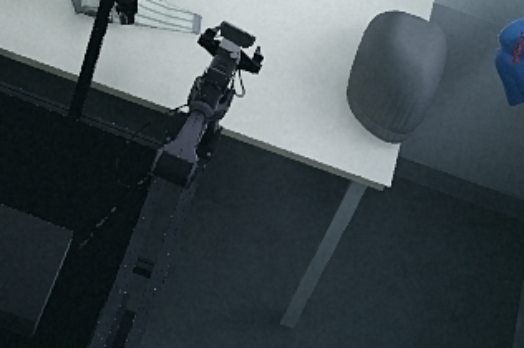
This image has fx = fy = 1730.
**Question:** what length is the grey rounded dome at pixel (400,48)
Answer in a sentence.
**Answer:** It's about 0.32 m long.

